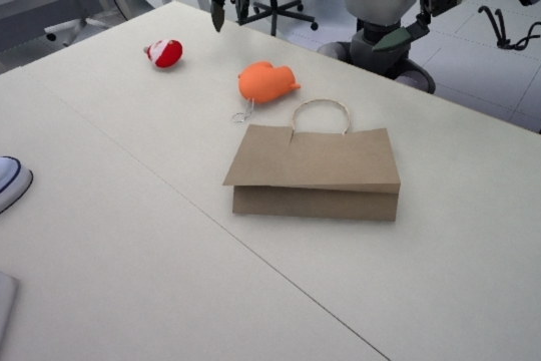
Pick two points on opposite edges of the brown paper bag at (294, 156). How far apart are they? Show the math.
Actual size: about 20.9 cm
Endpoints: (236, 153), (395, 162)
Size in the image = sqrt((395 - 236)^2 + (162 - 153)^2) = 159 px
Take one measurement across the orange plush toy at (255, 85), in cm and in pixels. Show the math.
Actual size: about 7.1 cm
Endpoints: (246, 68), (265, 102)
Size in the image = sqrt((265 - 246)^2 + (102 - 68)^2) = 39 px
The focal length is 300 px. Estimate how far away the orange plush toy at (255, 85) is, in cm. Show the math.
Distance = focal length * actual size / size in the image = 300 * 7.1 / 39 = 54.6 cm
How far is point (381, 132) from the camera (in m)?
0.443
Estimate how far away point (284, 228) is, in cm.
38.2
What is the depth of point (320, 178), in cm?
35.5
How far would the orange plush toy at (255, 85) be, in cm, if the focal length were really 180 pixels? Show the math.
Distance = focal length * actual size / size in the image = 180 * 7.1 / 39 = 32.8 cm
